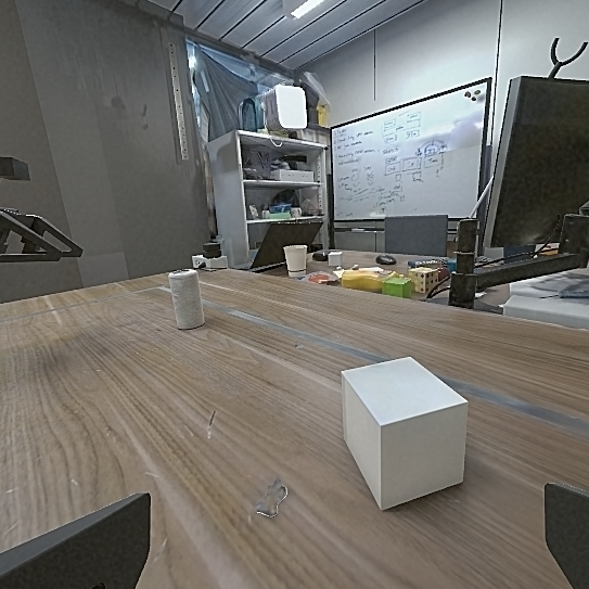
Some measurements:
the white cube located at (391,433) measured width = 95 mm.
Euclidean distance the white string spool located at (184,295) to the white cube located at (391,433) = 426 mm.
farther object (the white string spool located at (184,295) | the white cube located at (391,433)) = The white string spool.
